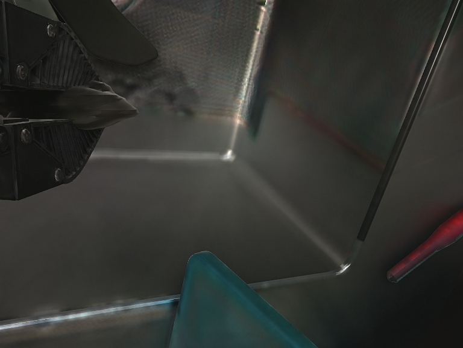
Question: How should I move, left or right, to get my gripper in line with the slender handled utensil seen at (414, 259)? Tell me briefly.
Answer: Going by the photo, right.

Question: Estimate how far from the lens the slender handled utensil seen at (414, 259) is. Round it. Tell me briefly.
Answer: The slender handled utensil seen at (414, 259) sits about 30 cm away.

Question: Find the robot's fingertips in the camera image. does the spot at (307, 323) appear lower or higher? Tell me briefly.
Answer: The spot at (307, 323) is lower in the camera image.

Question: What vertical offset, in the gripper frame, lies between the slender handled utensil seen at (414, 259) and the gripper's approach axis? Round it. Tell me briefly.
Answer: Offset is 11 cm down.

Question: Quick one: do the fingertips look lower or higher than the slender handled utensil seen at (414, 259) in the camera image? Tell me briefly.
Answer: The fingertips are higher in the camera image.

